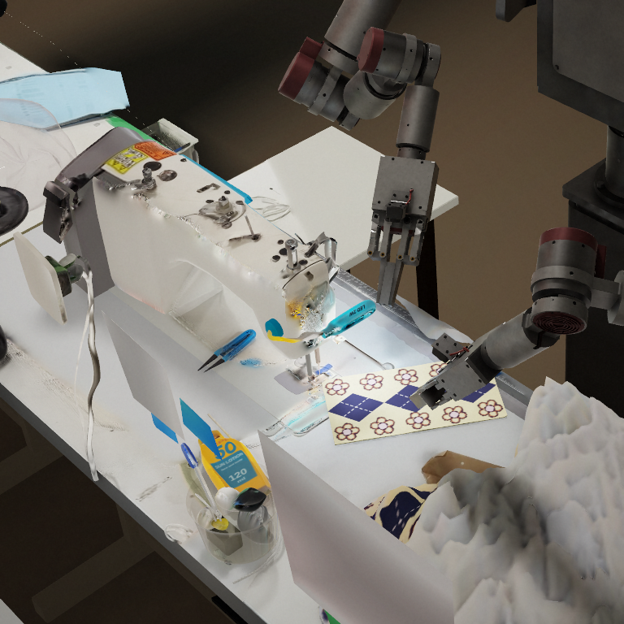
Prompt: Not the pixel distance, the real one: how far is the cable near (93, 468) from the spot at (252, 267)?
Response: 35cm

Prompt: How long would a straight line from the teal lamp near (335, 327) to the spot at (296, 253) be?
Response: 12cm

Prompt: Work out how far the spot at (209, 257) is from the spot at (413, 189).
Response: 32cm

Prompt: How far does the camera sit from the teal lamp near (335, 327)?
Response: 202cm

